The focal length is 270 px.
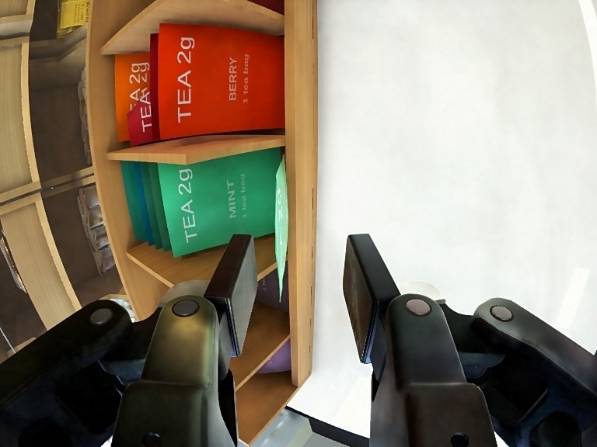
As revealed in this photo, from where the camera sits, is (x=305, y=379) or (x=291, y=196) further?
(x=305, y=379)

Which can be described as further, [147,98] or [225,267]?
[147,98]

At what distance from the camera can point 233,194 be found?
15.7cm

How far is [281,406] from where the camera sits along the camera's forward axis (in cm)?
19.7

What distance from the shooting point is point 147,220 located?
15.9 centimetres

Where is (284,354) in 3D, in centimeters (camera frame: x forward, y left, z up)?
(21.9, 1.3, -11.4)

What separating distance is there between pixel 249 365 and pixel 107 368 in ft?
0.458

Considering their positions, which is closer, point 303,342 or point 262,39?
point 262,39

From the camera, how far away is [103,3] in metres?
0.101

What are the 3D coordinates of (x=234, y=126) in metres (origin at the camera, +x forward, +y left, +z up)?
(0.138, 0.034, 0.052)

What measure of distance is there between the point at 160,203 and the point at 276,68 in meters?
0.103

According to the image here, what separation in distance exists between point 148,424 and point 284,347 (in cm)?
21.2

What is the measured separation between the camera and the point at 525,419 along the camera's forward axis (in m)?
0.032

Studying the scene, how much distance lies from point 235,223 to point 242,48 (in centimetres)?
10.3

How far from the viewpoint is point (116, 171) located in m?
0.150

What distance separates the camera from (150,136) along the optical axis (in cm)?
15.2

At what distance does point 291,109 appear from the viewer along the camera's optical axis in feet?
0.438
